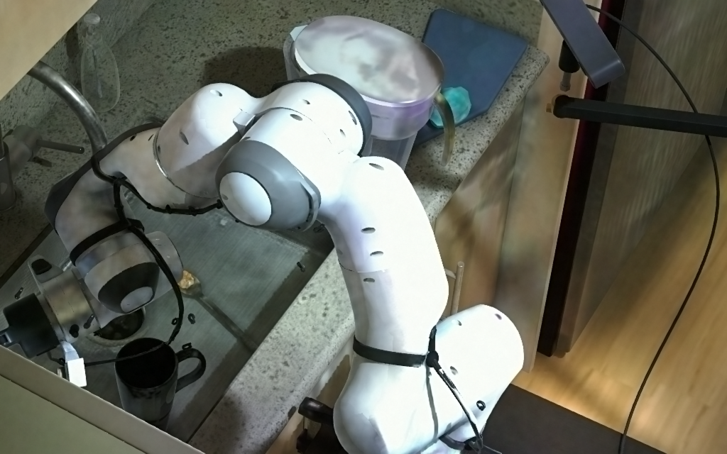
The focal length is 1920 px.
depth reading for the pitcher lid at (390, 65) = 2.71 m
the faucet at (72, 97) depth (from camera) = 2.56 m
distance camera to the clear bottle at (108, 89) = 2.94 m
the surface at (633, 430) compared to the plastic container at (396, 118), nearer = The plastic container at (396, 118)
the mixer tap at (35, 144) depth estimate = 2.85 m
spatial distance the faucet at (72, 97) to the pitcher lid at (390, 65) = 0.45 m
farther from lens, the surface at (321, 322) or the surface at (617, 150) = The surface at (617, 150)
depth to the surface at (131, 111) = 2.99 m
